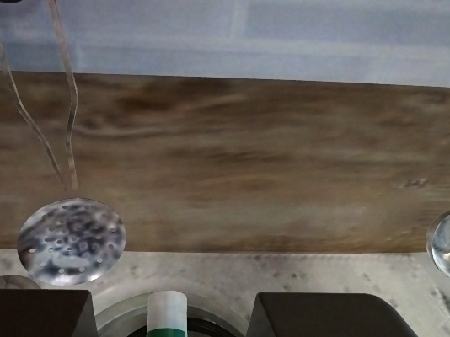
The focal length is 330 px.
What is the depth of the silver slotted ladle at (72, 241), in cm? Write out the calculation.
Real span ≈ 5.0 cm
Edge pixels: (16, 241), (125, 241)
Apparent span = 125 - 16 = 109 px
Depth = focal length × real span / apparent span = 330 × 5.0 / 109 = 15.1 cm
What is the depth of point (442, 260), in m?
0.175
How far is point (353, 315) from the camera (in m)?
0.045
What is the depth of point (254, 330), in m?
0.050
